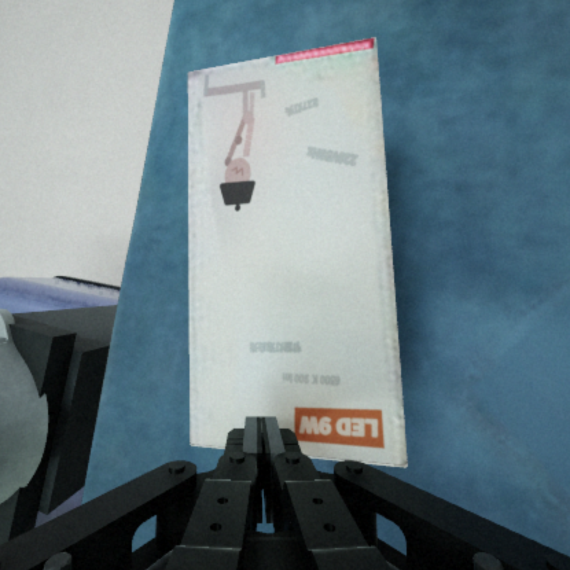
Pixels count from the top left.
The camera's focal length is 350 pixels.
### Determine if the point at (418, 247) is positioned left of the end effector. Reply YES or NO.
NO

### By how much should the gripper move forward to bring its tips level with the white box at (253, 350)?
about 25 mm

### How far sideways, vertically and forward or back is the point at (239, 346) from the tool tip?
left: 10 mm, up: 37 mm, forward: 27 mm

